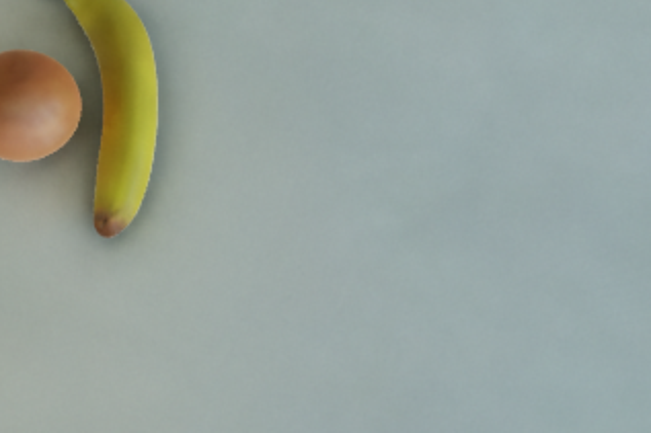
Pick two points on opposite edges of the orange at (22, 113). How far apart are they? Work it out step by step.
Physical size: about 6.8 cm
Endpoints: (22, 49), (22, 161)
Apparent size = 161 - 49 = 112 px
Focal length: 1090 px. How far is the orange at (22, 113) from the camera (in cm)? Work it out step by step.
Depth = focal length * physical size / apparent size = 1090 * 6.8 / 112 = 66.2 cm
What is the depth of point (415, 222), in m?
0.706
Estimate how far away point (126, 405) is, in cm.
65.3
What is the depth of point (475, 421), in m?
0.661
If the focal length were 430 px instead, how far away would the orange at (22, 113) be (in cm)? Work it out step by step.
Depth = focal length * physical size / apparent size = 430 * 6.8 / 112 = 26.1 cm
